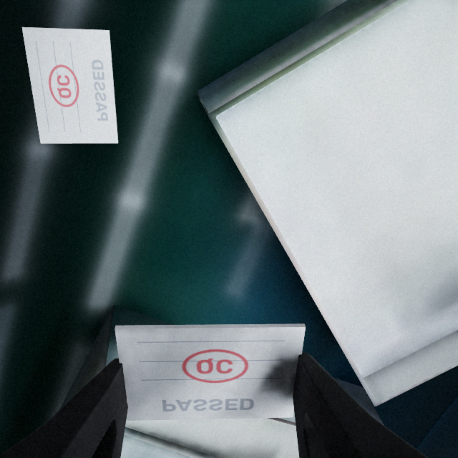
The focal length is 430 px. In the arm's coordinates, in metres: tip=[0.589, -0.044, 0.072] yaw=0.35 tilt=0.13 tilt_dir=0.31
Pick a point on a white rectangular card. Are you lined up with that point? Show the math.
White rectangular card: pixel (66, 81)
Where the gripper would land: (186, 208)
Error right in the image ≈ -0.048 m
Error up in the image ≈ 0.060 m
Image right, in the arm's axes = (cos(yaw), sin(yaw)) = (cos(0.35), sin(0.35)) = (0.939, 0.343)
Image up, in the arm's axes = (-sin(yaw), cos(yaw)) = (-0.343, 0.939)
Move = error right × image right + error up × image up = -0.048 × (0.939, 0.343) + 0.060 × (-0.343, 0.939) = (-0.066, 0.040) m
Goal = tip + move = (0.589, -0.044) + (-0.066, 0.040) = (0.523, -0.004) m
Length of the move = √((-0.066)² + 0.040²) = 0.077 m
Lined up (within 0.02 m)? 0.077 ≥ 0.02, so no
